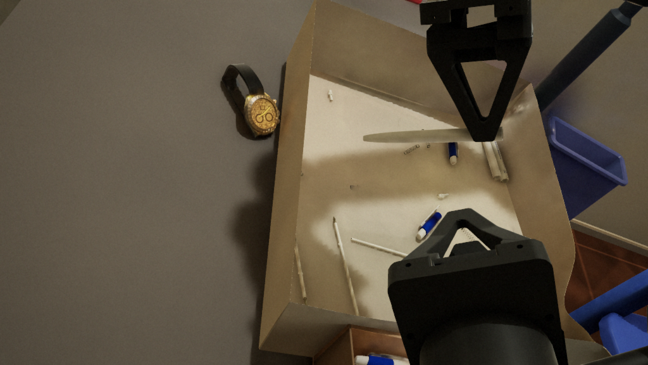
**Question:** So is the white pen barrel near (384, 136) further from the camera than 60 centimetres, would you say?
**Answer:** no

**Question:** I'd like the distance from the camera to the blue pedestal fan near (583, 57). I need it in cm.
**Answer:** 114.0

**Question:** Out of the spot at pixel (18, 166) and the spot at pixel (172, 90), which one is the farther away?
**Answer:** spot at pixel (172, 90)

